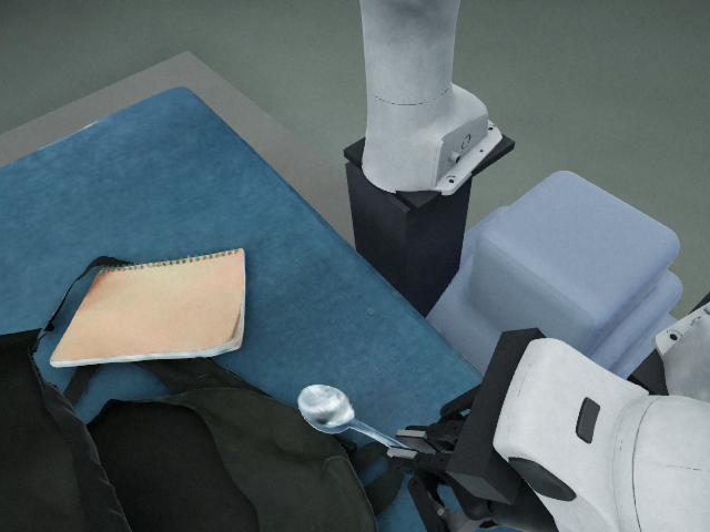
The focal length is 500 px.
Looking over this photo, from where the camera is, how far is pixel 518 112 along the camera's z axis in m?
2.06

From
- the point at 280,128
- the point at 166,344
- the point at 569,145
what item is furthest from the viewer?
the point at 280,128

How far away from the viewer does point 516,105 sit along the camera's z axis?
6.843 ft

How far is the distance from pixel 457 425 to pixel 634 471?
0.15 meters

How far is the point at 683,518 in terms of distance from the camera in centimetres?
20.5

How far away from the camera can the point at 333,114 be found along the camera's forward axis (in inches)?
84.53

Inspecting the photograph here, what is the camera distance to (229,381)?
22.27 inches

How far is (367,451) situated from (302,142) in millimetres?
1709

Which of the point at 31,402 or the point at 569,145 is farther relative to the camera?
the point at 569,145

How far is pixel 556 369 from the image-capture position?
0.24 m

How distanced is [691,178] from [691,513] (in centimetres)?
192.9

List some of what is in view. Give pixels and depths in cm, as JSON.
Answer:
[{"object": "silver spoon", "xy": [316, 405], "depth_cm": 45.2}, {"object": "tan spiral notebook", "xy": [171, 310], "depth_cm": 62.5}]

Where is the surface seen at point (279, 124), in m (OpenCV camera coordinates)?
(-0.323, -0.602, 2.135)

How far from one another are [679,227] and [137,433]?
173.1cm

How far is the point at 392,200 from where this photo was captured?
728mm

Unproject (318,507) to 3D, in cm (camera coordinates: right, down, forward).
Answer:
(-3.3, 22.3, 46.4)

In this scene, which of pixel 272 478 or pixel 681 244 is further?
pixel 681 244

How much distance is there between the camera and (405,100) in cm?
61.3
